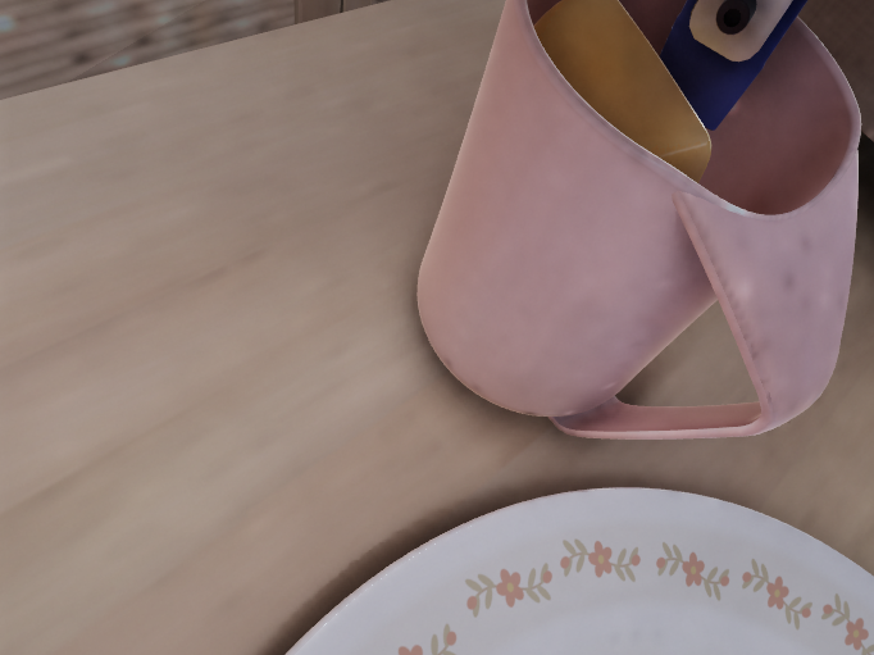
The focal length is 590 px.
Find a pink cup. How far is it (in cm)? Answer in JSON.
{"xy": [552, 318], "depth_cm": 14.0}
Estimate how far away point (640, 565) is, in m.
0.16
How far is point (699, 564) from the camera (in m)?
0.17
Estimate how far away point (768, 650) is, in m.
0.17
